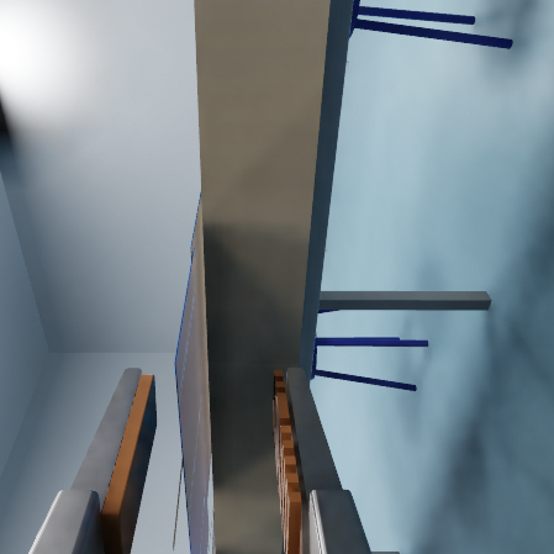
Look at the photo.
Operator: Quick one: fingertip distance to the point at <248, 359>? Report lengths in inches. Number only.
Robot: 0.9
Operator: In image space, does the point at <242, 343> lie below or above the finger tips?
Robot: above
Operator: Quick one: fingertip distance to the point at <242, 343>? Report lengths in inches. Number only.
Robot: 0.8
